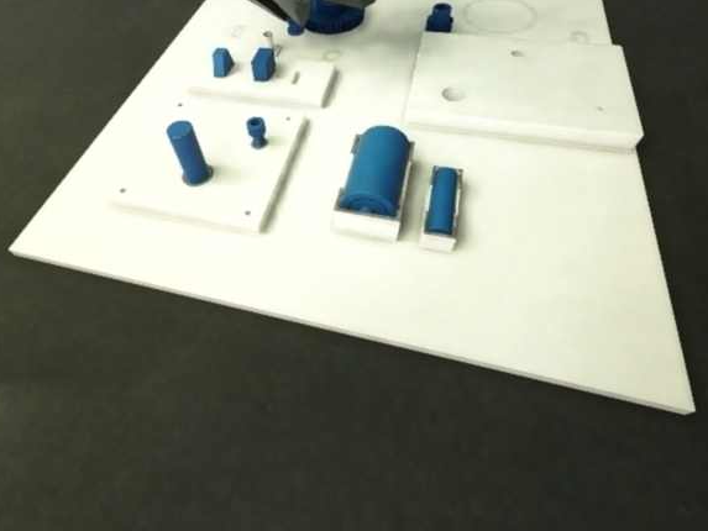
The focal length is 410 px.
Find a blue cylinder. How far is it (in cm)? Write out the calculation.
Pixel: (179, 138)
Endpoints: (175, 121), (202, 182)
Span in the image = sqrt((202 - 175)^2 + (182 - 121)^2) = 67 px
Real span ≈ 4.3 cm
Distance = focal length * real span / span in the image = 410 * 4.3 / 67 = 26.3 cm
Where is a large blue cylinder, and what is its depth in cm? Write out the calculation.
Pixel: (383, 175)
Endpoints: (352, 164), (403, 174)
Span in the image = sqrt((403 - 352)^2 + (174 - 164)^2) = 52 px
Real span ≈ 3.1 cm
Distance = focal length * real span / span in the image = 410 * 3.1 / 52 = 24.4 cm
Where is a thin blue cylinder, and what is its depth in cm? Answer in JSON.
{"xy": [441, 195], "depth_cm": 24.8}
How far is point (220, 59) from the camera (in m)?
0.338
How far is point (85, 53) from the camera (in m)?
0.413
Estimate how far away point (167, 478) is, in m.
0.193
